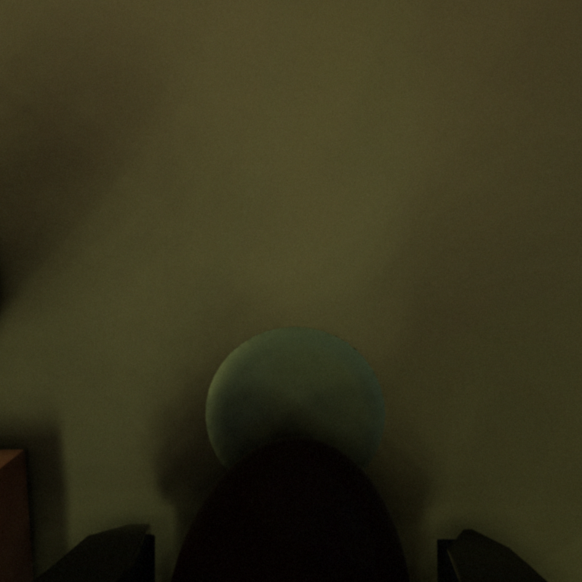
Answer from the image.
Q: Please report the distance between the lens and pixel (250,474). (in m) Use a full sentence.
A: Along the camera's viewing axis, pixel (250,474) is 0.089 meters out.
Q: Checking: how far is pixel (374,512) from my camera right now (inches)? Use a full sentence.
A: In camera coordinates, pixel (374,512) has a depth of 3.5 inches.
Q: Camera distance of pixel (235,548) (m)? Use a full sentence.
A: Along the camera's viewing axis, pixel (235,548) is 0.082 meters out.
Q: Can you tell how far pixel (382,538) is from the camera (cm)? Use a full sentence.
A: The z-distance from the camera to pixel (382,538) is 8.6 centimeters.
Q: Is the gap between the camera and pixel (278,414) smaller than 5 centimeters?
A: no
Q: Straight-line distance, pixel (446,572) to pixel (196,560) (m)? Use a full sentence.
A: In the real scene, pixel (446,572) and pixel (196,560) are separated by 0.039 meters, point to point.
